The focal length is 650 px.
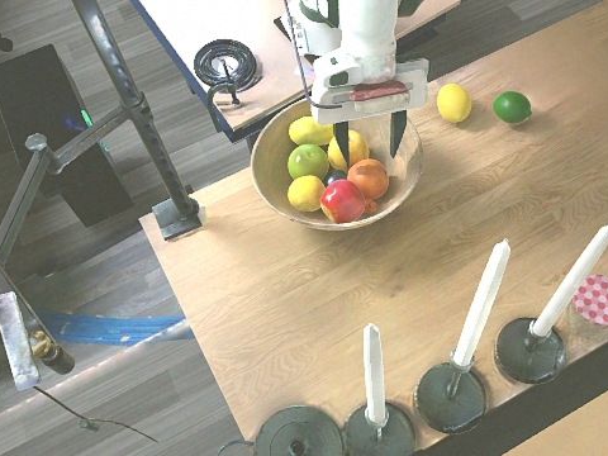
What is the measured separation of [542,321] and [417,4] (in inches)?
21.41

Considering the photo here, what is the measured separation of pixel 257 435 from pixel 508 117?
775 mm

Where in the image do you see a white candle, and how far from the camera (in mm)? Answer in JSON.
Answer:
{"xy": [470, 326], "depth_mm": 764}

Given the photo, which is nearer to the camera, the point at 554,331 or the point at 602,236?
the point at 602,236

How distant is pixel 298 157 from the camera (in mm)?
1211

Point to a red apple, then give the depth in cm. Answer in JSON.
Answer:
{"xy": [337, 198], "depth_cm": 113.0}

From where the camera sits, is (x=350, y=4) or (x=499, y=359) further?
(x=499, y=359)

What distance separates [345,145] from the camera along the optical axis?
113.4 centimetres

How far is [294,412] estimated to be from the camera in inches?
41.55

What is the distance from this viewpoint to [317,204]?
3.871ft

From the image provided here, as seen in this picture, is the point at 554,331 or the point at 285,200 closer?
the point at 554,331

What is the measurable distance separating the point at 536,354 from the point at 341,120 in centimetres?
51.2

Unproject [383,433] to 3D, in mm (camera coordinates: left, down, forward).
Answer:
(-127, 330, 1032)

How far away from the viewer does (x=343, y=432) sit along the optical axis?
1.04m

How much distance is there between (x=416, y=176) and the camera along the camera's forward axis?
1144mm

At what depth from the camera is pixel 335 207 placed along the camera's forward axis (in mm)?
1132

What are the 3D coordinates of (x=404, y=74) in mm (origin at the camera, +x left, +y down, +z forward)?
(-166, -254, 1063)

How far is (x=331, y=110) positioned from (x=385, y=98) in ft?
0.33

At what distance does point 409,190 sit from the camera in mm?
1129
